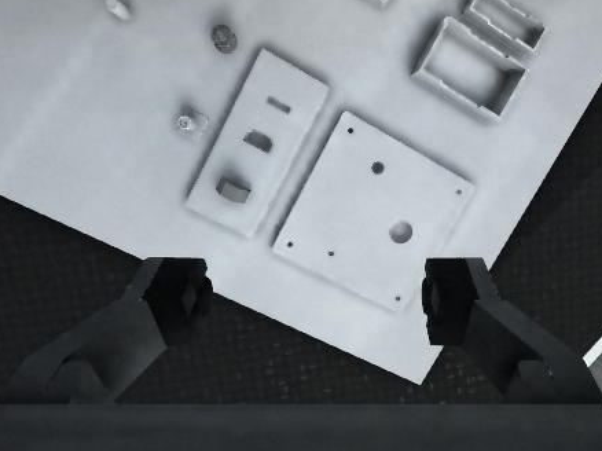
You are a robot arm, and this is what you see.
more distant: the point at (329, 208) or the point at (3, 409) = The point at (329, 208).
nearer of the point at (455, 330) and the point at (114, 182) = The point at (455, 330).
camera-to-point at (186, 50) distance = 27.2 centimetres.
camera-to-point at (546, 41) distance = 26.9 centimetres.
